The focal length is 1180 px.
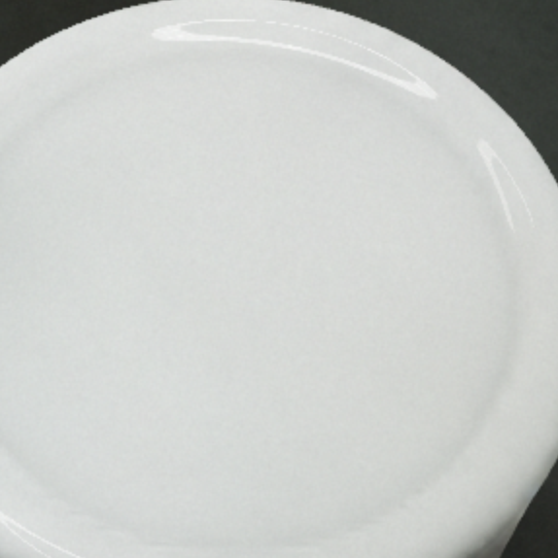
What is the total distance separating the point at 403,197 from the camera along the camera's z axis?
12.7cm

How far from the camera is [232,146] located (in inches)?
5.08

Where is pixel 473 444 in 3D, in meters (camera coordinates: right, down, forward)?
(0.018, 0.016, 0.112)

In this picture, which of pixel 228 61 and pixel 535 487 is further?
pixel 228 61

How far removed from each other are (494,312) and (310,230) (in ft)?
0.068

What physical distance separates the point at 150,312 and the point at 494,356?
3.5 centimetres

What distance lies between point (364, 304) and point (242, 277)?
13 mm

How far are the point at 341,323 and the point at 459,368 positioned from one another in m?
0.012

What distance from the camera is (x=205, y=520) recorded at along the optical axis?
108 mm

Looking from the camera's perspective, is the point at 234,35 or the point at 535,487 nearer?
the point at 535,487

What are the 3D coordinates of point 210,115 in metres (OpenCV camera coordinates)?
(-0.008, -0.018, 0.131)

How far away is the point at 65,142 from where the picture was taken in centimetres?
12.8

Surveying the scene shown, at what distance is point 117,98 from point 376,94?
0.095ft

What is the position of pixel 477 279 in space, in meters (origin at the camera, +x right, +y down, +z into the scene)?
(0.020, 0.000, 0.123)

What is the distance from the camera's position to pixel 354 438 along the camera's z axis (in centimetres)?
11.3

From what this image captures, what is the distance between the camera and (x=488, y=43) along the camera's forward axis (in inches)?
11.07

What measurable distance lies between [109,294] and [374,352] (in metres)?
0.027

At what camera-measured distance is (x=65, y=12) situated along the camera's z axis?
0.279m

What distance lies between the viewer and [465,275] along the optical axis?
123 mm

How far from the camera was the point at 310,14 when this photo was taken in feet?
0.445
